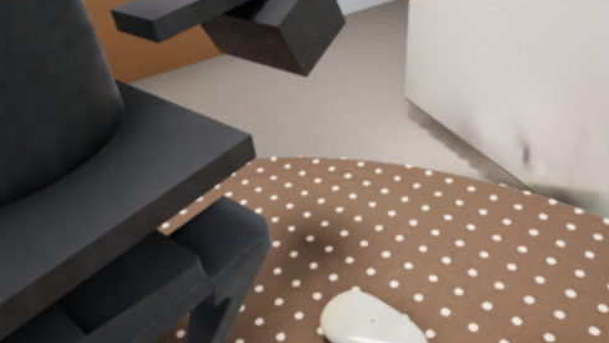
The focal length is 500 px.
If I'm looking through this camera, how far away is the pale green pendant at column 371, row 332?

~19.0 cm

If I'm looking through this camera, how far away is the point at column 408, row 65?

~148.4 cm

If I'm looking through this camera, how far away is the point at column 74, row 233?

~8.5 cm

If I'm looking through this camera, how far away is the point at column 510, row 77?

~111.2 cm

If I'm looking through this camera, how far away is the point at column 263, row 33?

~15.1 cm

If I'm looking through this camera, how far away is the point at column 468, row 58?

~122.2 cm

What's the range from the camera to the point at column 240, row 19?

~15.1 cm

